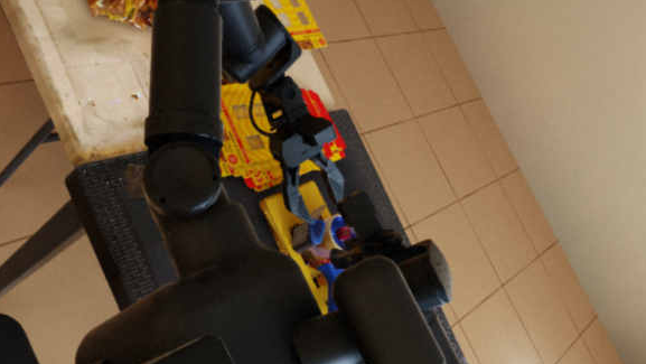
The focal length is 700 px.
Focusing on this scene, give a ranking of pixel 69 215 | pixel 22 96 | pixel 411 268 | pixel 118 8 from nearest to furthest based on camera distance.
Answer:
pixel 411 268, pixel 69 215, pixel 118 8, pixel 22 96

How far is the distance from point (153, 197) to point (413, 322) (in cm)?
30.5

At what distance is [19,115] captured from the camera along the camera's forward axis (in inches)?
79.94

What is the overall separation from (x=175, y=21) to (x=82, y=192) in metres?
0.50

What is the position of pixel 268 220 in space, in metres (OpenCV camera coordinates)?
(-0.115, 0.080, 1.461)

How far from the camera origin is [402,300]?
28.18 inches

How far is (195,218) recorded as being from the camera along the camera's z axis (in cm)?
76.6

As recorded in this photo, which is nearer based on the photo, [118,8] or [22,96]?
[118,8]

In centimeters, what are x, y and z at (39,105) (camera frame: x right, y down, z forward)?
(-84.7, -22.8, 208.7)

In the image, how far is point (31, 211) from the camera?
1.94 meters

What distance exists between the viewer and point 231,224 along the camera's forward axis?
77.4cm

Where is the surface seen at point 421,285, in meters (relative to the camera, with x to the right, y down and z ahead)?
(0.136, 0.143, 0.962)

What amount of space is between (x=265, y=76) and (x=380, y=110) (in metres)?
2.11

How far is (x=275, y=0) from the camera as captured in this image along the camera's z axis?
1820 mm

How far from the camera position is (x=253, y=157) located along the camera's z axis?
57.97 inches

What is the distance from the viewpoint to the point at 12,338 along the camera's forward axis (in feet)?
4.79

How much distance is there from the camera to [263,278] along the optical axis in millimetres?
746

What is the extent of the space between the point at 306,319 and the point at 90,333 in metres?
0.24

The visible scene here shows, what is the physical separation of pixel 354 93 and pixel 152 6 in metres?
1.78

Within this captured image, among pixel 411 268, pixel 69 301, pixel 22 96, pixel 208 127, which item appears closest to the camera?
pixel 208 127

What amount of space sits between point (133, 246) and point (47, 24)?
1.511 feet

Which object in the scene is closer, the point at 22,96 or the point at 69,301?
the point at 69,301
